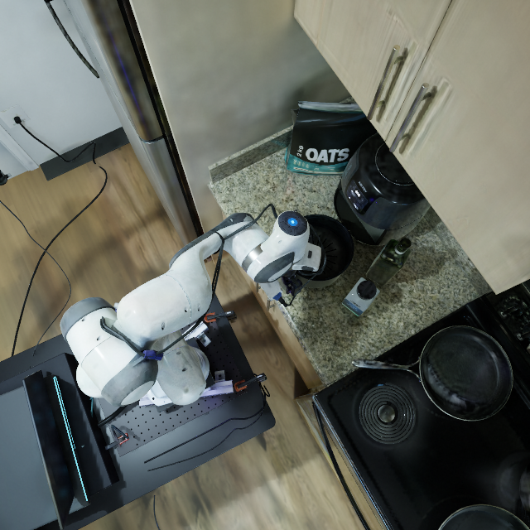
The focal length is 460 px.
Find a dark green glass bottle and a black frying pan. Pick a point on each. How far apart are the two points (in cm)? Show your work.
Dark green glass bottle: pixel (378, 275), depth ≈ 147.3 cm
Black frying pan: pixel (463, 386), depth ≈ 138.3 cm
Offset across the image ≈ 40.6 cm
Depth offset = 147.3 − 138.3 = 9.0 cm
Straight-line distance = √(offset across the image² + depth offset²) = √(40.6² + 9.0²) = 41.6 cm
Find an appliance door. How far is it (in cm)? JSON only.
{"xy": [134, 95], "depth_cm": 113.3}
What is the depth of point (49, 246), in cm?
254.1
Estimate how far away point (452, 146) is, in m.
0.831
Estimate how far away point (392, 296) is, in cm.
153.5
